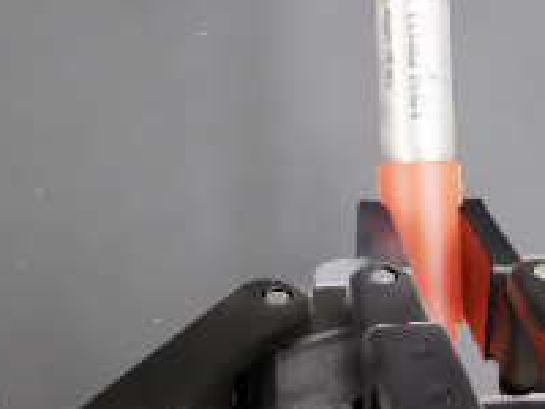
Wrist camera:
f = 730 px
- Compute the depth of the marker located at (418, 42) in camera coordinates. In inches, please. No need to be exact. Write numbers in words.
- Six inches.
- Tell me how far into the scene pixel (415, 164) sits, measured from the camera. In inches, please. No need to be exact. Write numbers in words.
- Six inches.
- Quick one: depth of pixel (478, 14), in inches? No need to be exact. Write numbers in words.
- Eleven inches.
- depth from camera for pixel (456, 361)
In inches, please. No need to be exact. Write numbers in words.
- Four inches.
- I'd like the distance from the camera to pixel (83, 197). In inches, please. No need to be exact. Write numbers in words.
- Eleven inches.
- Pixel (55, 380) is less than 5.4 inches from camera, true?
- No.
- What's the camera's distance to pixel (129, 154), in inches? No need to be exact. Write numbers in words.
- Eleven inches.
